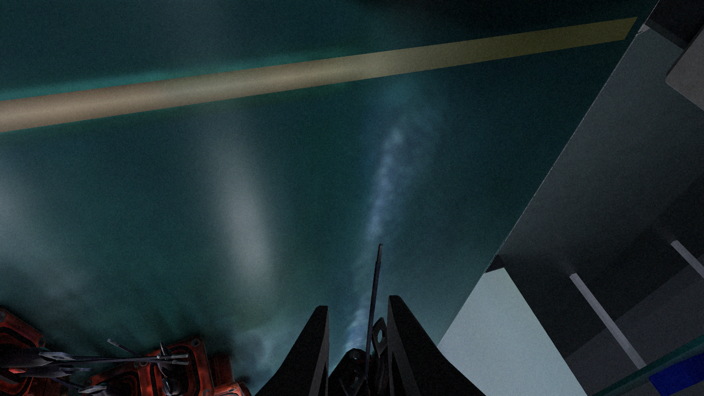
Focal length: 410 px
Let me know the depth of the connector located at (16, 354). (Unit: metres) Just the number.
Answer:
0.171
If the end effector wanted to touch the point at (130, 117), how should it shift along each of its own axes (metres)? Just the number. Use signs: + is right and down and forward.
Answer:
(-0.073, -0.045, +0.042)
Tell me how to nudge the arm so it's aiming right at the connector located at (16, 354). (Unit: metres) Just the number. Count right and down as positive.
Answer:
(-0.140, +0.051)
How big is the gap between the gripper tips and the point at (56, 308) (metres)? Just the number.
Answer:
0.159
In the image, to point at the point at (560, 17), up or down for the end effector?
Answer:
up
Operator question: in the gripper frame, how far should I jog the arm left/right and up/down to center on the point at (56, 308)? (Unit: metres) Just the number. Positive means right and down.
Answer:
(-0.140, +0.052)
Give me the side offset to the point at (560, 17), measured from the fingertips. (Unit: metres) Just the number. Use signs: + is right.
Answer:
+0.080
